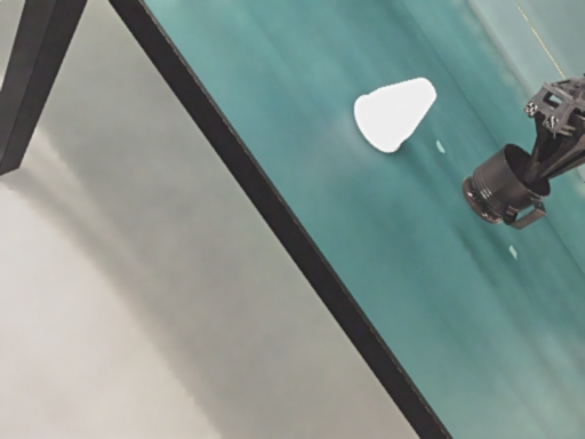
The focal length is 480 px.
Say how far the dark handled container seen at (487,188) is from pixel (341,151). [centimetres] No need to be exact.
17 cm.
Give me the depth of the white cup seen at (407,106). [centimetres] No need to be exact.
55 cm.
Which is further off, pixel (534,86) or the dark handled container seen at (487,188)?
Pixel (534,86).
Which one is closer to the lens, pixel (349,272) or pixel (451,233), in this image?
Pixel (349,272).
